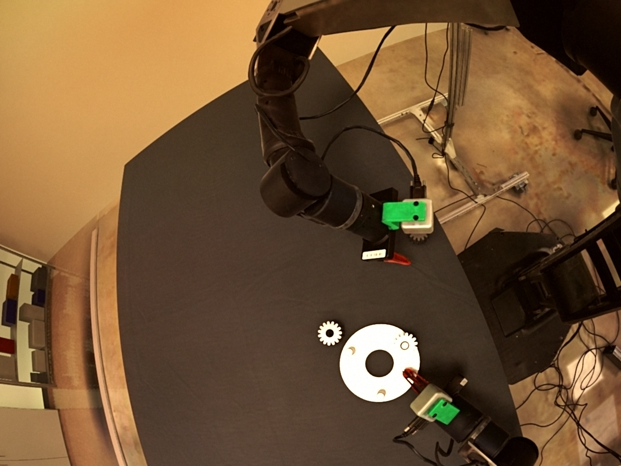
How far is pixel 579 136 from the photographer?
3.716ft

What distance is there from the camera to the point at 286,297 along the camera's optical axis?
1.744ft

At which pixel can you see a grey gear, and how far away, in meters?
[400,339], 0.407 meters

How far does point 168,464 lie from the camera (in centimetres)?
46.5

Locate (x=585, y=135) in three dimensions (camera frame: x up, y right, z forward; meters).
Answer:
(0.672, 1.903, 1.149)

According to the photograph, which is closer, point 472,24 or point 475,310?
point 472,24

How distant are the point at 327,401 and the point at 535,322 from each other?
0.901m

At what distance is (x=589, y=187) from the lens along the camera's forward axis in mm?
1066

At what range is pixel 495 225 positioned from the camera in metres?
1.239

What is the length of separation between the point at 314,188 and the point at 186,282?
488 millimetres

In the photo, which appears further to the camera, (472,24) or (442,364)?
(442,364)

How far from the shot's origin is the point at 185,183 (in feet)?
2.477

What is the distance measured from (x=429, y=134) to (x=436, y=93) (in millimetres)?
404

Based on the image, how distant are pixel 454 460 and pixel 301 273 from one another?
468 mm

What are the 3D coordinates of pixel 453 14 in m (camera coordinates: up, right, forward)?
(0.194, 0.128, 0.169)

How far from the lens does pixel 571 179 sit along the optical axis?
1.128m

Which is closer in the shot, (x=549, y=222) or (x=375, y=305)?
(x=375, y=305)

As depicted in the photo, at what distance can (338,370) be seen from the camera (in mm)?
451
